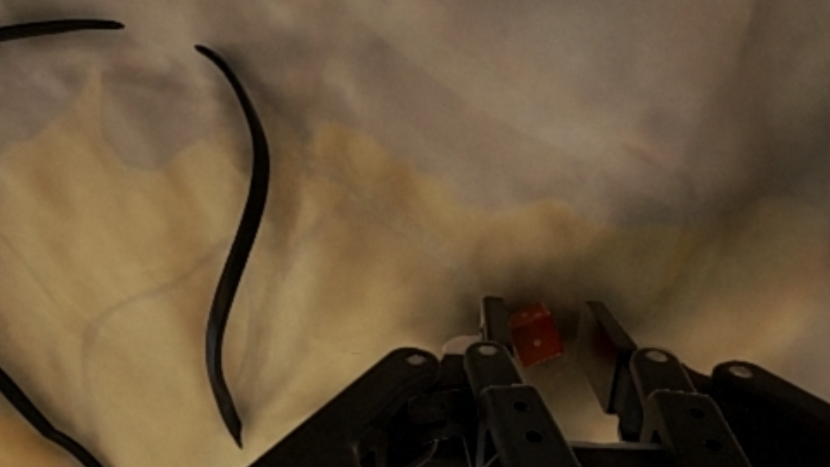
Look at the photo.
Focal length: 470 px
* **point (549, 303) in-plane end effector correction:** 0.2 inches right, then 0.1 inches up.
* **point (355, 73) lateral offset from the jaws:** 2.5 inches left.
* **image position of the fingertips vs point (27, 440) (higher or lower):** Higher.
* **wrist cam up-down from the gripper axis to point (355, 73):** 3.3 inches up.
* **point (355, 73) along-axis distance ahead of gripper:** 0.6 inches.
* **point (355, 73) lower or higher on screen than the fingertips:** Higher.
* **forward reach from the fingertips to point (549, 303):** 0.4 inches.
